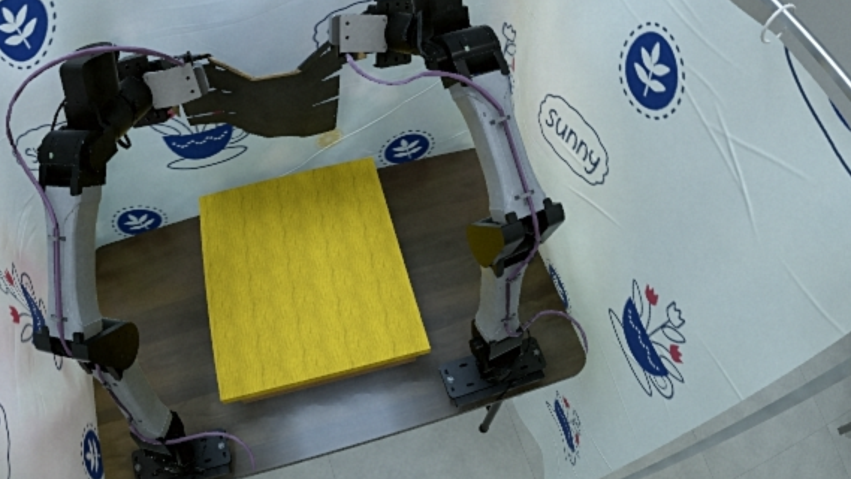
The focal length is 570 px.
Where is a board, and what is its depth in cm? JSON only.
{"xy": [329, 271], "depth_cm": 105.6}
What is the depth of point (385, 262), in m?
1.07
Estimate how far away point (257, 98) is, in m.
0.88
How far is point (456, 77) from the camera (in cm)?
60.8
